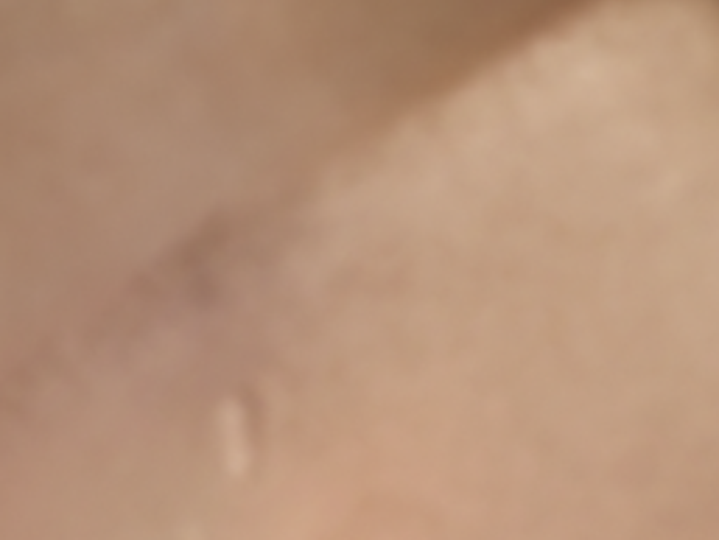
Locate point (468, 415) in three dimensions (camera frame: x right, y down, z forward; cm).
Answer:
(10.0, 13.4, 104.5)

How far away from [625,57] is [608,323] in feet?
0.886

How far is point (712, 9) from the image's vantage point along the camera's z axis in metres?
1.130

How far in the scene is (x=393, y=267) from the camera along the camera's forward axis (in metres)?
1.080

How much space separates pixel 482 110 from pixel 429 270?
173 millimetres

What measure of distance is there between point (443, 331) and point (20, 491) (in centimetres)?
43.2

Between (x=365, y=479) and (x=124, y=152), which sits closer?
(x=365, y=479)

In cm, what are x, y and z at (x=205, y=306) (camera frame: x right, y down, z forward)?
(-15.1, 3.6, 107.8)

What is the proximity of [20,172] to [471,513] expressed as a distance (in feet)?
1.844

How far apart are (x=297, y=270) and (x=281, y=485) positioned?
20.6cm

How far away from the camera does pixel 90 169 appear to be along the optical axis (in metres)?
1.117

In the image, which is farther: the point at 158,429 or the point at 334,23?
the point at 334,23

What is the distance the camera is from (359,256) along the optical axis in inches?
42.68

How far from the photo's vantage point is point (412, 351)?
3.479ft

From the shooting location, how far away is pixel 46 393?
1.064m

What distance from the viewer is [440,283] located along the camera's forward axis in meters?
1.075

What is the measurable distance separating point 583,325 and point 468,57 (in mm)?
293

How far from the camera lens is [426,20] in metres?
1.140

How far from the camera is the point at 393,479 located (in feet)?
3.390

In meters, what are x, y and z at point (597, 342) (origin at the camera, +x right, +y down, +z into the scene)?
(0.219, 0.067, 1.056)

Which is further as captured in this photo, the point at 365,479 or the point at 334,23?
the point at 334,23
